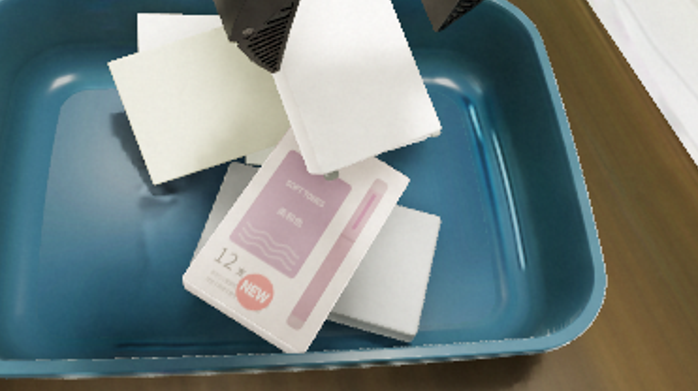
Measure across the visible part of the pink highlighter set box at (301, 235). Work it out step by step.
Real size: about 7.5 cm
Edges: (240, 197), (355, 270)
Size in the image = sqrt((355 - 240)^2 + (270 - 197)^2) = 136 px
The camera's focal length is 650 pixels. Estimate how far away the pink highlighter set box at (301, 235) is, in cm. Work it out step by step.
Distance = focal length * real size / size in the image = 650 * 7.5 / 136 = 35.8 cm
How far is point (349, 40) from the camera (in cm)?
36.1
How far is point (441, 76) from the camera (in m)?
0.473
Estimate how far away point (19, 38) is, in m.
0.407
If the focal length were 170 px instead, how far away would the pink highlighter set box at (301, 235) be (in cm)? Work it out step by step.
Distance = focal length * real size / size in the image = 170 * 7.5 / 136 = 9.4 cm
